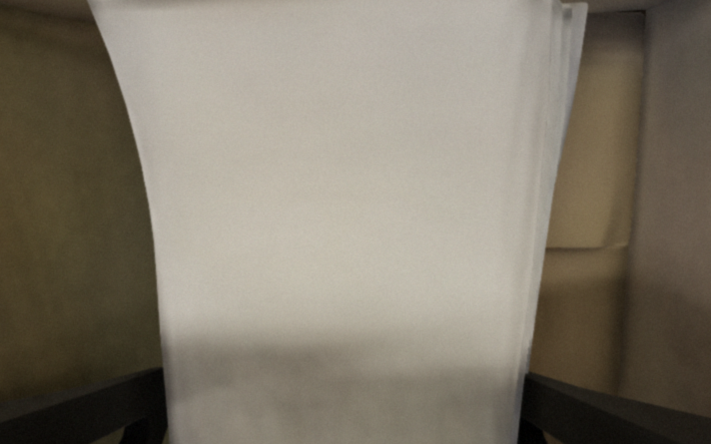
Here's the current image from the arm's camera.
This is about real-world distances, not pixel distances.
The distance of point column 613, row 333 from point column 706, row 404 is about 5.9cm.
The distance of point column 12, row 321 from point column 21, row 149 is about 3.7cm.
The distance of point column 235, row 69 from point column 687, row 287 is about 12.0cm.
